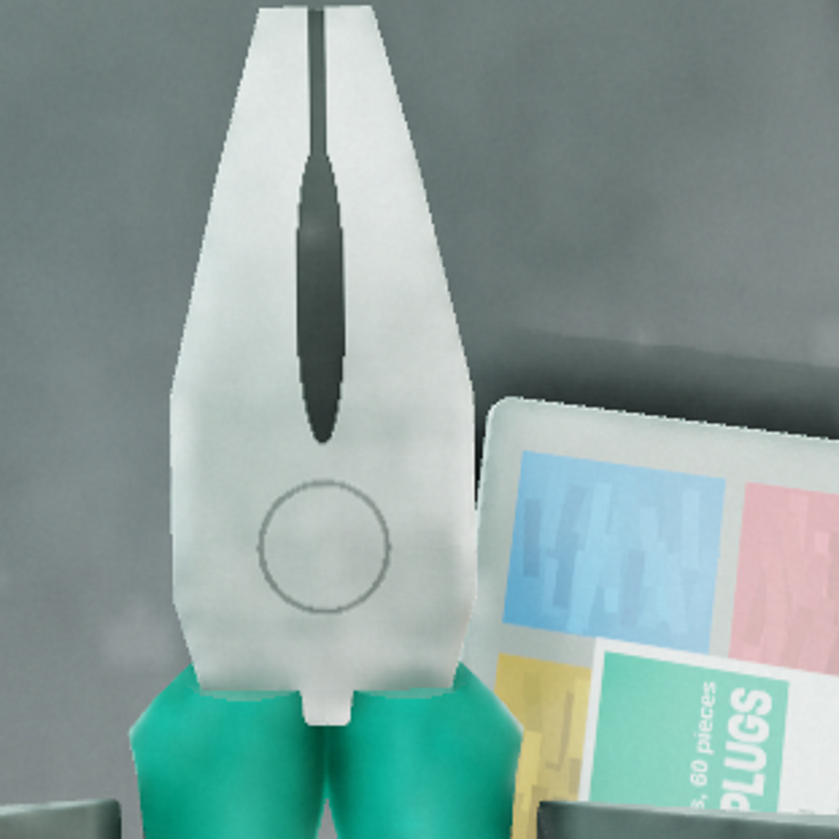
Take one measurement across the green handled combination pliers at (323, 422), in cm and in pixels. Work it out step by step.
True size: about 6.3 cm
Opposite edges: (319, 8), (328, 798)
Size in the image = sqrt((328 - 319)^2 + (798 - 8)^2) = 790 px
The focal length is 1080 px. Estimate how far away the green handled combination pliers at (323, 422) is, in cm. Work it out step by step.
Depth = focal length * true size / size in the image = 1080 * 6.3 / 790 = 8.6 cm
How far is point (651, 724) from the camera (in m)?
0.157
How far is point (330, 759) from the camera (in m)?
0.086
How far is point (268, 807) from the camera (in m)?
0.082
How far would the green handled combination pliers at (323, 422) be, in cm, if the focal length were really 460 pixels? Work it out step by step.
Depth = focal length * true size / size in the image = 460 * 6.3 / 790 = 3.7 cm
